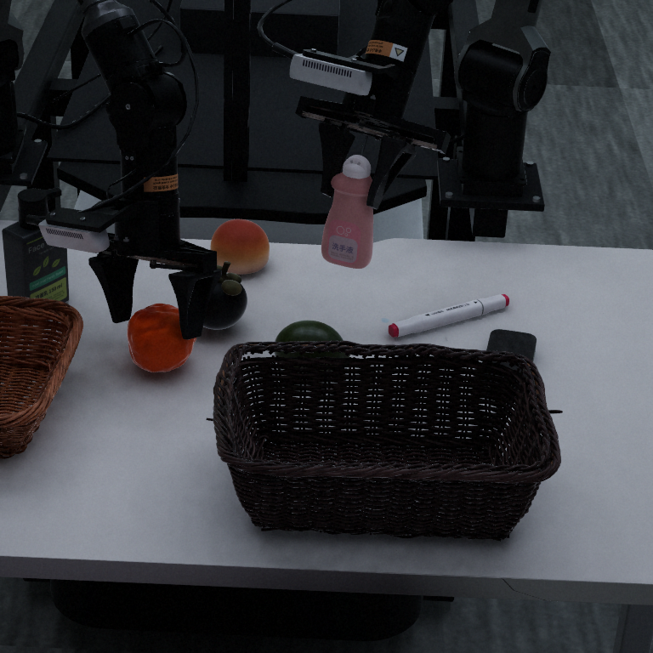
Question: Can you tell me which is farther away, the dark brown wicker basket at [451, 516] or the pink bottle at [349, 240]?
Answer: It would be the pink bottle.

Question: How far does the white marker pen at [456, 314] lie from the point of view of this shot? Give it in feet. A rough figure will do.
Answer: I'd estimate 6 feet.

Question: I need to know if the orange tangerine at [149, 336] is closer than 8 feet to the camera. Reply YES or NO.
Answer: YES.

Question: What's the camera's distance to pixel [622, 646]? Give it in feet. A rough figure will do.
Answer: Roughly 7 feet from the viewpoint.

Question: Pixel [499, 301] or pixel [458, 623]: which one is nearer the camera?
Answer: Pixel [499, 301], I think.

Question: Where along the depth axis is pixel [508, 74], counting from the camera? Give it in feet. A rough figure will do.
Answer: Maybe 6 feet.

Question: Less than 9 feet between the lens and pixel [62, 258]? Reply YES or NO.
Answer: YES.

